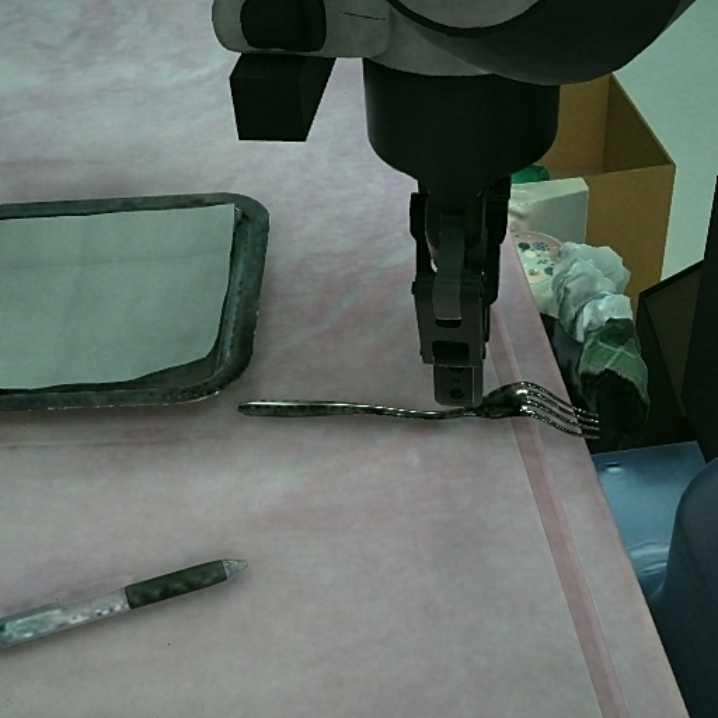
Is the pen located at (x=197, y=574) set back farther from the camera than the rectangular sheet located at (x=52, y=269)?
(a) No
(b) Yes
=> a
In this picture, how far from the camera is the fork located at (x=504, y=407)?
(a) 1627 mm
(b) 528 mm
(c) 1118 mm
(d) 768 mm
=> b
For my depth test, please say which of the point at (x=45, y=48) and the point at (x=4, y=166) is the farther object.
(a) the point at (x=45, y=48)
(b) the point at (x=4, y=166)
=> a
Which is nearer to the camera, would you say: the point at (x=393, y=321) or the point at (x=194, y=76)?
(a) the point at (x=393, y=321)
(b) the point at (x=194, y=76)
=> a
